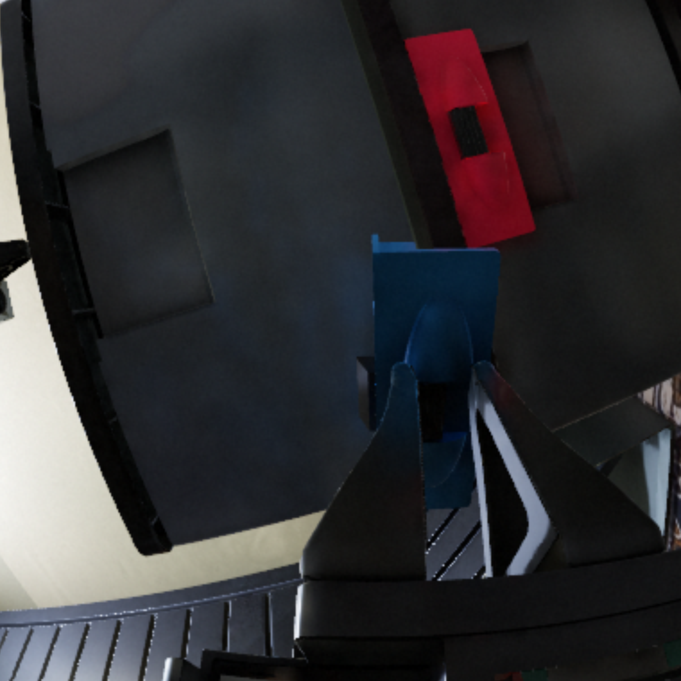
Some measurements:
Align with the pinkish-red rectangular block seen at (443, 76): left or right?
Right
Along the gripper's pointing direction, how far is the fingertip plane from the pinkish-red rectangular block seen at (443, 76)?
Roughly 12.8 cm
